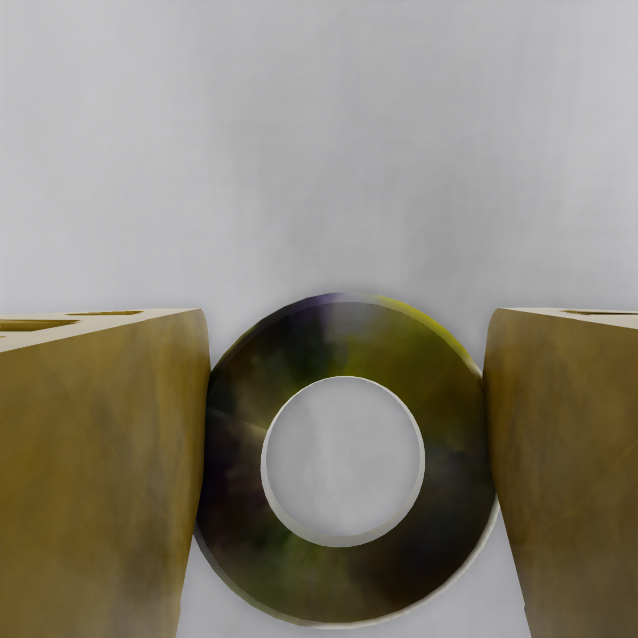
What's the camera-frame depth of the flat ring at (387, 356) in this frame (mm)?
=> 73mm
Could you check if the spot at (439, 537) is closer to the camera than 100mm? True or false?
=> True
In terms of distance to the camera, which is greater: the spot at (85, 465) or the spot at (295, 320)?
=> The spot at (295, 320)
